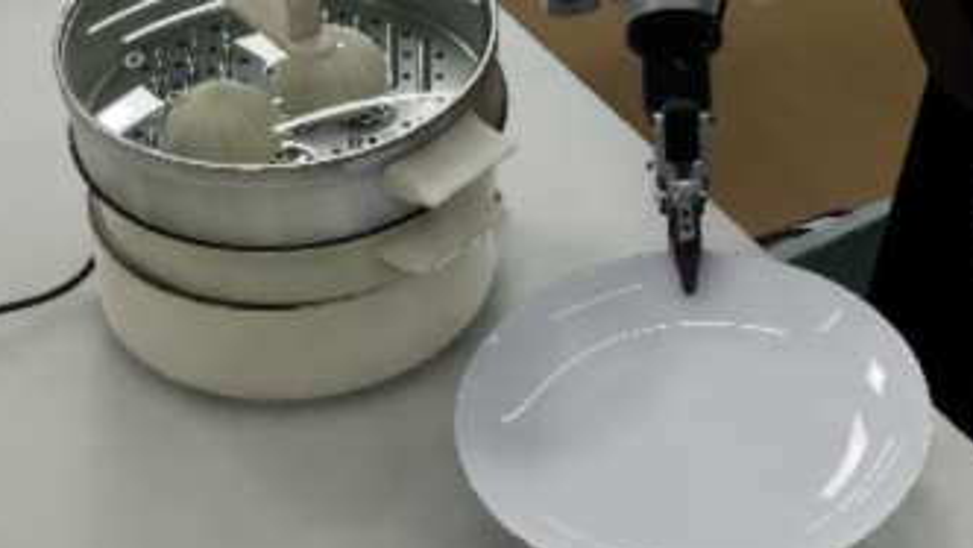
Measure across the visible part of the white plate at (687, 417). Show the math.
Physical size ≈ 30.9 cm
Opposite edges: (454, 420), (931, 420)
Size in pixels = 931 - 454 = 477 px
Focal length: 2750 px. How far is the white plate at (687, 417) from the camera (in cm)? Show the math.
Depth = focal length * physical size / size in pixels = 2750 * 30.9 / 477 = 178.1 cm
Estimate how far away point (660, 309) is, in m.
1.868
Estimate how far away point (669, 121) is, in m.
1.860
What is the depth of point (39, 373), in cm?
190.3
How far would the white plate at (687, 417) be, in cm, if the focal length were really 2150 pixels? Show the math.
Depth = focal length * physical size / size in pixels = 2150 * 30.9 / 477 = 139.3 cm
